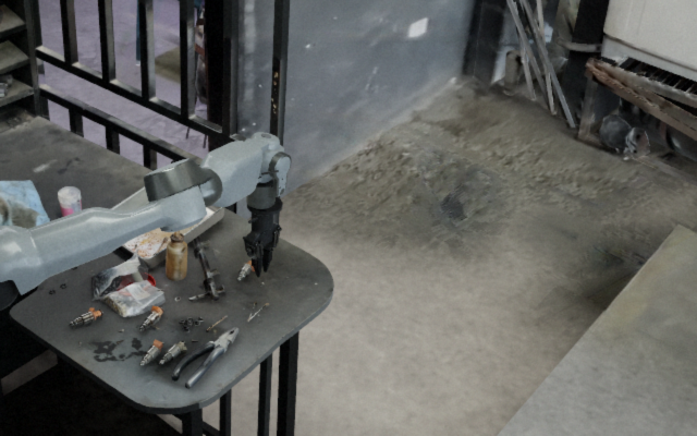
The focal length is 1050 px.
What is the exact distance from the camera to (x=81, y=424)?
10.682 ft

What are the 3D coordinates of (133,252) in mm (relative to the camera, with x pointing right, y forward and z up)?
(-490, 2389, -78)

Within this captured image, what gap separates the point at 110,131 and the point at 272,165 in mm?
844

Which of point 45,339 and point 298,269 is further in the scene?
point 298,269

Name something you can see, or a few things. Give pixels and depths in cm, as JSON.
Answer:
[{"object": "black handled pliers", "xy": [223, 339], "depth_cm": 221.7}, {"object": "black barred gate", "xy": [107, 77], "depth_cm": 273.0}, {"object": "fuel rail", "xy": [211, 288], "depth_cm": 234.3}, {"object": "grey fuel injector", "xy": [170, 352], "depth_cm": 216.1}, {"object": "tan squeeze bottle", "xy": [172, 273], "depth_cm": 237.2}]

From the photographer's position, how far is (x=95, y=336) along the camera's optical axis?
7.286ft

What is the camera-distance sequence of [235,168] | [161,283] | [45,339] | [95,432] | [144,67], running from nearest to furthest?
[235,168] < [45,339] < [161,283] < [144,67] < [95,432]

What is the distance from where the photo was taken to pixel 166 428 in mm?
3263

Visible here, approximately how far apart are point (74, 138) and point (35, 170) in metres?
0.18

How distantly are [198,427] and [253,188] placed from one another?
59.3 centimetres

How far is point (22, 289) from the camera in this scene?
1773 mm

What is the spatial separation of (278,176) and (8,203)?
755 mm

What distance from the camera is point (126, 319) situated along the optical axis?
2.27 meters

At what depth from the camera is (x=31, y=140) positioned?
2837 mm

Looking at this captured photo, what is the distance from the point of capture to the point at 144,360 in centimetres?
214.6

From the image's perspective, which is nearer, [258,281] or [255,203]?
[255,203]

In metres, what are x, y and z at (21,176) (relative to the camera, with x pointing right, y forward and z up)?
(-0.841, 2.693, 0.108)

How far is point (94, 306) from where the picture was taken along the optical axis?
229.7cm
